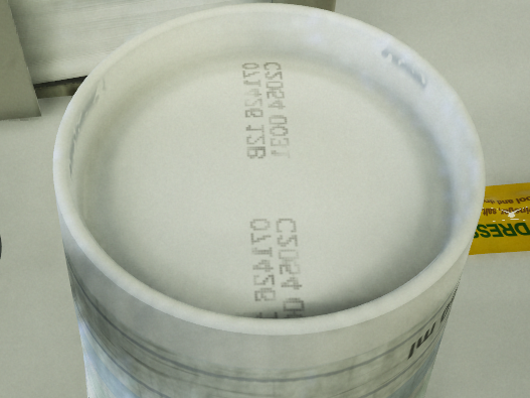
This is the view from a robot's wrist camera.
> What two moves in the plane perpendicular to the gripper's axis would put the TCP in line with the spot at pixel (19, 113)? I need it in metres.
Move the gripper 0.086 m to the left and 0.044 m down.
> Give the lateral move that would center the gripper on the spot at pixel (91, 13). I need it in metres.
Close to 0.054 m to the left.
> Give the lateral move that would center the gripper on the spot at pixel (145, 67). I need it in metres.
Close to 0.020 m to the left.
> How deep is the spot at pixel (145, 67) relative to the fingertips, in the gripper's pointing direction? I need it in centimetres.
Approx. 1.4 cm.
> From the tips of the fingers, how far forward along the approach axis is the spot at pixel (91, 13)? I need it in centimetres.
Still 16.2 cm.
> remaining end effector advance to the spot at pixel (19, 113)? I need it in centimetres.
Roughly 16.3 cm ahead of the tips.
